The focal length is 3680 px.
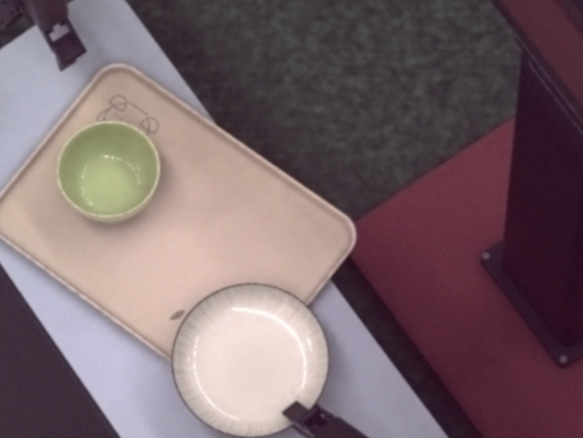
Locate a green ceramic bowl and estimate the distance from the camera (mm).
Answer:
[128,166], 4392 mm

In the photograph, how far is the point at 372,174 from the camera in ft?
16.551

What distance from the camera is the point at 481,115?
5.070m

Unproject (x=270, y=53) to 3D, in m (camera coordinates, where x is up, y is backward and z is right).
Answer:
(0.229, -5.109, -0.029)

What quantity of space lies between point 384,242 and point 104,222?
696 millimetres

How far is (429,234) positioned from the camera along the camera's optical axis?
16.346ft

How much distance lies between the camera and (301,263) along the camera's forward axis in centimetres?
435.6

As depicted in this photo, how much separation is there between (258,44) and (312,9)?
0.091 m

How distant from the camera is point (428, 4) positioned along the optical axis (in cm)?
512.8

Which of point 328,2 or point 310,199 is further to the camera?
point 328,2

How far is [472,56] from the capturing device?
509.9 cm

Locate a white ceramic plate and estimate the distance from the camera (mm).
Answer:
(270,338), 4280 mm

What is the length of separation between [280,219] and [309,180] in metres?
0.672

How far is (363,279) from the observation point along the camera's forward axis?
499.4cm

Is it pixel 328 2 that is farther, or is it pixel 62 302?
pixel 328 2

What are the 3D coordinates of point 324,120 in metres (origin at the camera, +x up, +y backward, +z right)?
(0.136, -5.074, 0.045)

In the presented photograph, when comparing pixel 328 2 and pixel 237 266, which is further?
pixel 328 2

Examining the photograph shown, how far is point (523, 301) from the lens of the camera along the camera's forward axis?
4.935 metres

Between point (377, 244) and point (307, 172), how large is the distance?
153 millimetres
